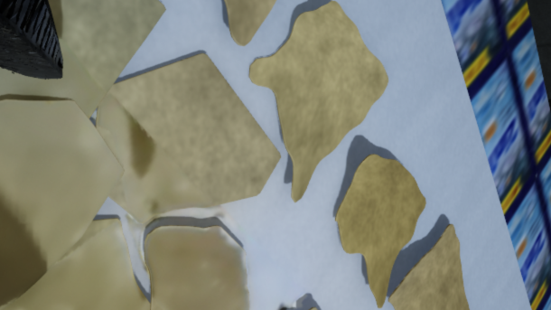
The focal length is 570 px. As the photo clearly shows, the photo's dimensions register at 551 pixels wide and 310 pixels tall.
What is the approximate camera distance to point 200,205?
10.24 inches

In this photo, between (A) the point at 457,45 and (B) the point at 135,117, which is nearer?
(B) the point at 135,117

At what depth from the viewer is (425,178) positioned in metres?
0.389

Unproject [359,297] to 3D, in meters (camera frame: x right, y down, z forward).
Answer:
(0.052, 0.088, 0.350)

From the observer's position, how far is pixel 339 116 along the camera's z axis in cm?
32.1

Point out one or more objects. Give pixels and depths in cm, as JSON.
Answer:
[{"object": "thin flat sheet", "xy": [14, 201], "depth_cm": 20.2}]

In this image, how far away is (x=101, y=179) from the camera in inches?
8.88

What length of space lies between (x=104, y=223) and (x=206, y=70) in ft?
0.265

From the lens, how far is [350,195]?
325 mm

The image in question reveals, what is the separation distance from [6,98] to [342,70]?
179mm

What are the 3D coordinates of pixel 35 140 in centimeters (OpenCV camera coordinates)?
(-8.7, -0.5, 20.8)

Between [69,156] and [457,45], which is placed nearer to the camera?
[69,156]

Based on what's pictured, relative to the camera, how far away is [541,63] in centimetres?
186.5

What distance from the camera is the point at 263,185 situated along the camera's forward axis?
0.285 metres

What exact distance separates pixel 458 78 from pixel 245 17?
0.206 meters

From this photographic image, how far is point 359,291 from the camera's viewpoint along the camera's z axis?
1.144ft

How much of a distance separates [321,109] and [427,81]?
0.108 meters

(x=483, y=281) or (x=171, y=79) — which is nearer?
(x=171, y=79)
